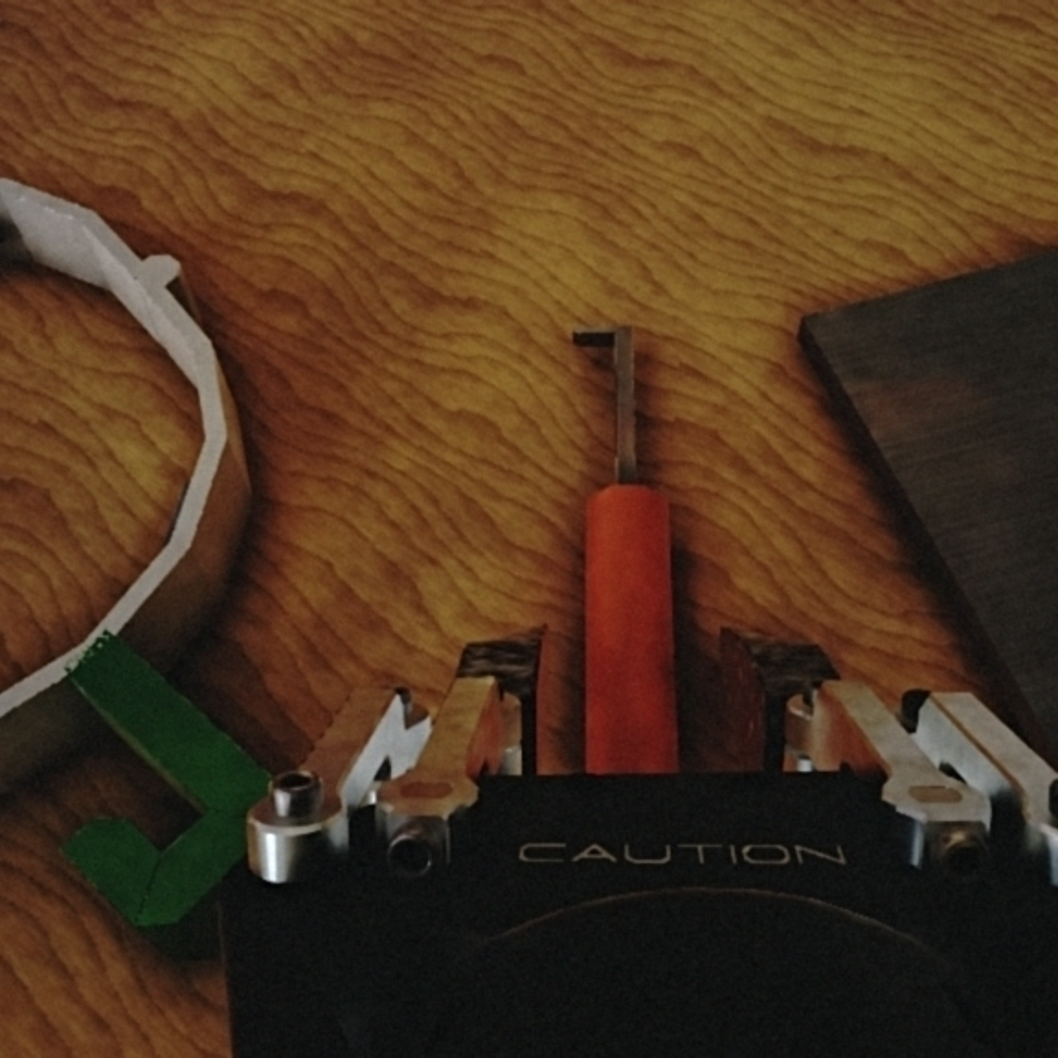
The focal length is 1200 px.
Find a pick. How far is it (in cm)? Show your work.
Pixel: (636, 562)
Edges: (586, 551), (670, 548)
Size in pixels = sqrt((670 - 586)^2 + (551 - 548)^2) = 84 px
True size ≈ 1.7 cm
Distance from the camera = focal length * true size / size in pixels = 1200 * 1.7 / 84 = 24.3 cm
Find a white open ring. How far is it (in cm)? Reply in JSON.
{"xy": [166, 739], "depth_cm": 21.4}
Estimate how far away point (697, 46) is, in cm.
35.6
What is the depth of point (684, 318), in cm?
29.7
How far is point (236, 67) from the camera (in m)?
0.356
